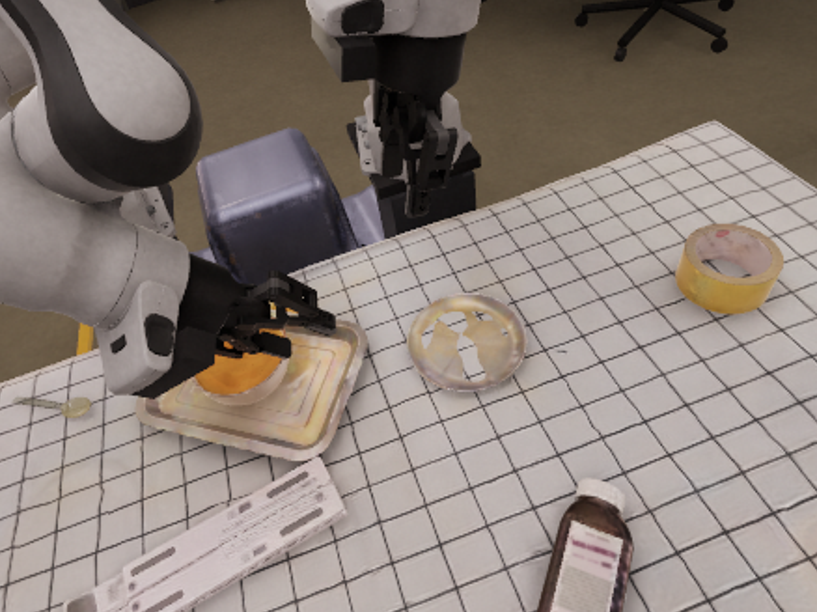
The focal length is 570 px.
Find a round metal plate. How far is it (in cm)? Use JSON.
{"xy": [491, 353], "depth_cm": 66.4}
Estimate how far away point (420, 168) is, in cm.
47.4
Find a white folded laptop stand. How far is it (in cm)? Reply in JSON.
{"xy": [211, 560], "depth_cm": 54.5}
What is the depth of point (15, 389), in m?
0.755
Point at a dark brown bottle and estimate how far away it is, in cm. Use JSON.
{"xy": [601, 571], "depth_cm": 46.2}
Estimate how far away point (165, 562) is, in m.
0.552
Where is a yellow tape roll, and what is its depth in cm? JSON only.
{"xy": [711, 241], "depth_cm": 67.8}
